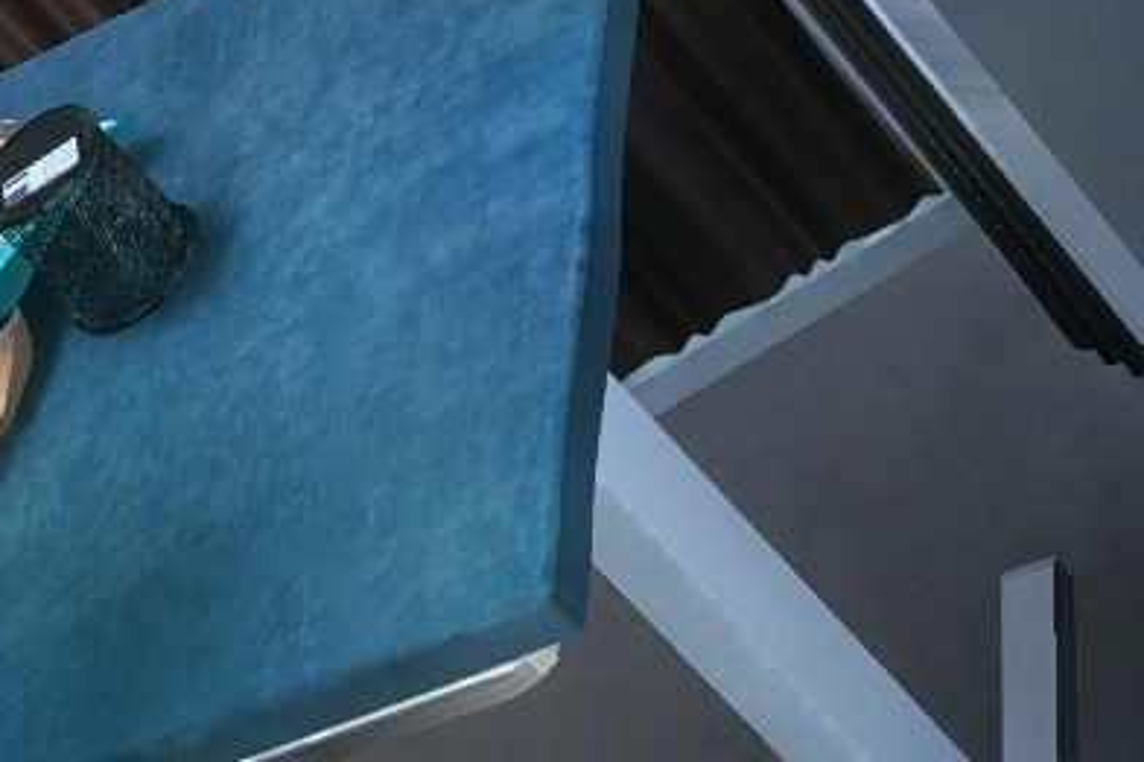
Prompt: How much jaw opening does the black mesh pen holder require?
Response: 0.08 m

Prompt: How far is the black mesh pen holder from where the picture was taken?
Response: 2.13 m

Prompt: The black mesh pen holder — how long is it?
Response: 0.13 m

